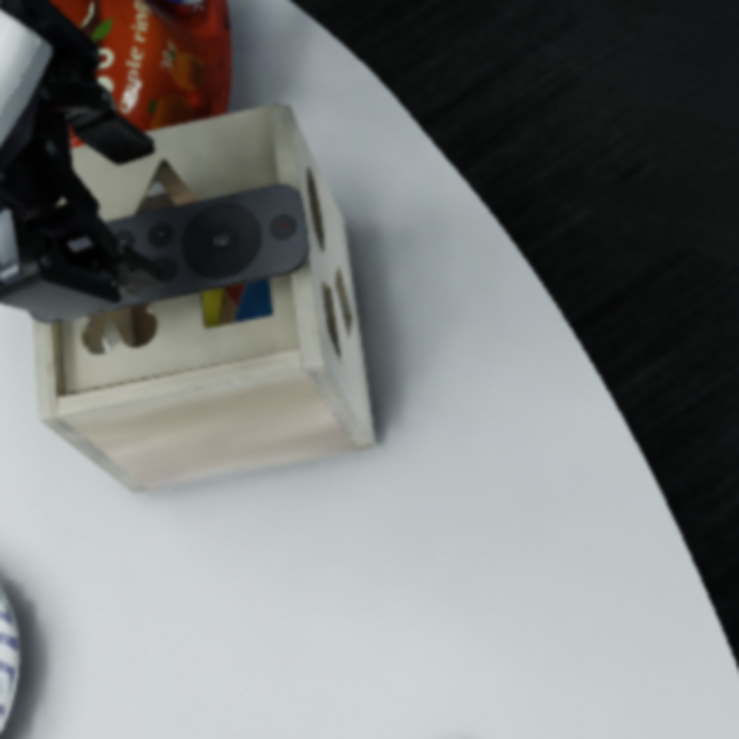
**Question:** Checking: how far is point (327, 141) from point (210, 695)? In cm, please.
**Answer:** 32.9 centimeters

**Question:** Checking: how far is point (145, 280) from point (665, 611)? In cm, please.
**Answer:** 31.6 centimeters

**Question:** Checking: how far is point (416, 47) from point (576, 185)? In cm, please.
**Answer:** 26.7 centimeters

